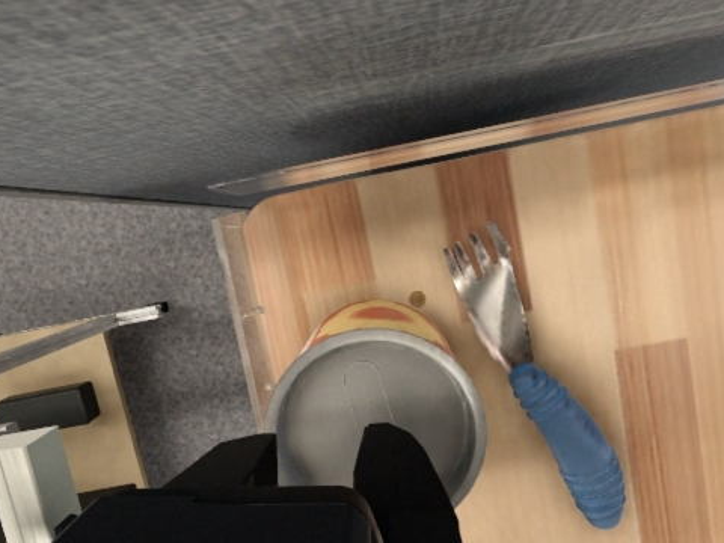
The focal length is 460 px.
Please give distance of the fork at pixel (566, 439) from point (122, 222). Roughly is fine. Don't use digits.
Eighty-one centimetres.

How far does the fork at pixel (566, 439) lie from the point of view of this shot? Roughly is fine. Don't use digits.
Seventeen centimetres.

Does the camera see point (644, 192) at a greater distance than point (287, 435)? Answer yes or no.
Yes.

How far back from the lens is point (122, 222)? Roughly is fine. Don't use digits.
Eighty centimetres.

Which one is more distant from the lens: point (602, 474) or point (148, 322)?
Point (148, 322).

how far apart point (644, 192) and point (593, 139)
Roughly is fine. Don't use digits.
Three centimetres.

